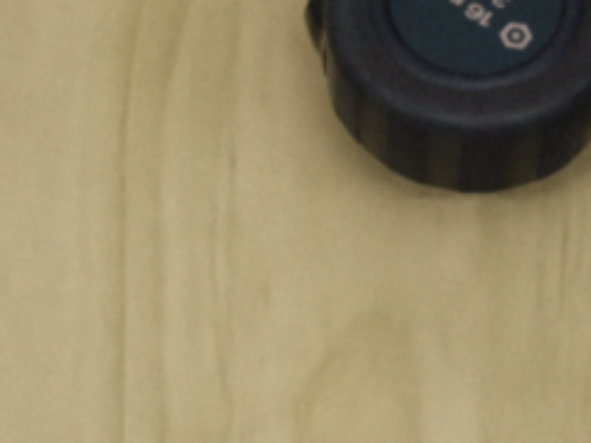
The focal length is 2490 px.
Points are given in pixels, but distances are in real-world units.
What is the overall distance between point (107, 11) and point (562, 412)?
13.3 cm

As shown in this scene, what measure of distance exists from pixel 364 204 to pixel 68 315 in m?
0.064

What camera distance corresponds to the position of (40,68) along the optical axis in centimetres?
53.0

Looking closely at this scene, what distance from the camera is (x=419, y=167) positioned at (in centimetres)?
49.1

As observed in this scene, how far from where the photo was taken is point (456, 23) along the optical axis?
48.8cm

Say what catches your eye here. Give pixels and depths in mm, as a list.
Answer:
- tape measure (426, 3): 490 mm

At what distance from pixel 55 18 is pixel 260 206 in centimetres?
6.4

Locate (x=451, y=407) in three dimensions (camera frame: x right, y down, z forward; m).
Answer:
(0.031, 0.036, 0.490)

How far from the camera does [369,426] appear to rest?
0.489 m

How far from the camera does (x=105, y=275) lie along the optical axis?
19.98 inches

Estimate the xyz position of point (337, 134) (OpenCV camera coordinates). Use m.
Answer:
(0.009, -0.018, 0.518)

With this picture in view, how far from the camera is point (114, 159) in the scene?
0.519m

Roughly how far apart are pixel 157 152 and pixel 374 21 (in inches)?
2.36

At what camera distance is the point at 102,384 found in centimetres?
49.7

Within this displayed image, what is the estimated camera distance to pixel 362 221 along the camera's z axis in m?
0.509
